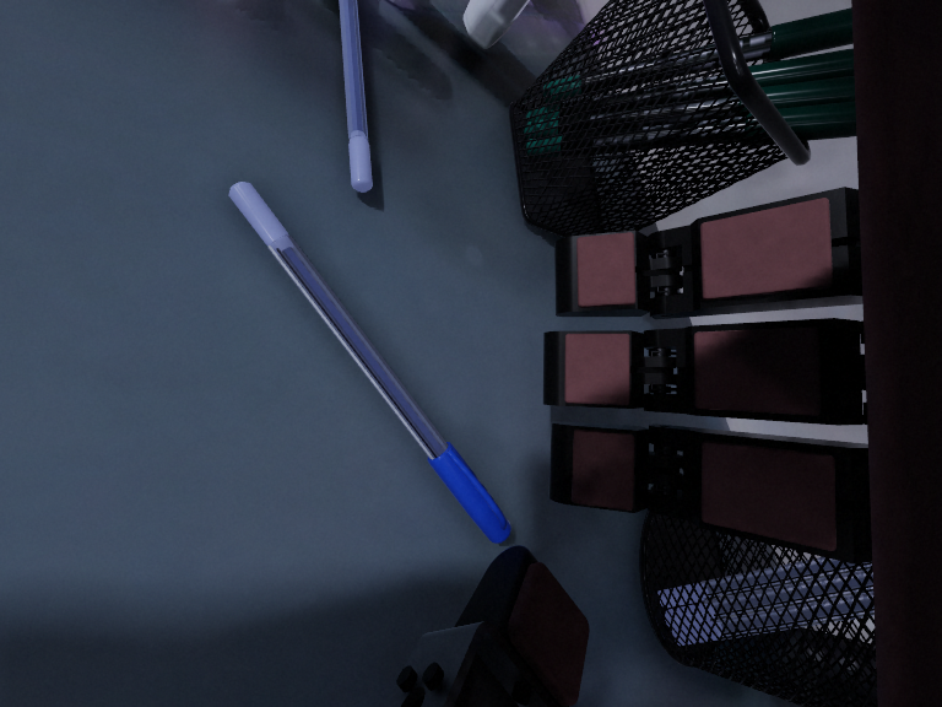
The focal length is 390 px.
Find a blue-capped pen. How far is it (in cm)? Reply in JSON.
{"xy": [375, 365], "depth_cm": 12.2}
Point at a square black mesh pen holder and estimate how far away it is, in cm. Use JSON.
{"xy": [570, 190], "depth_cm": 22.6}
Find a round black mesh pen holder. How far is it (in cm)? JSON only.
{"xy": [688, 549], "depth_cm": 21.4}
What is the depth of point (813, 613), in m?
0.137
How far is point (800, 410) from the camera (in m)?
0.105
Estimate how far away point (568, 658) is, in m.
0.088
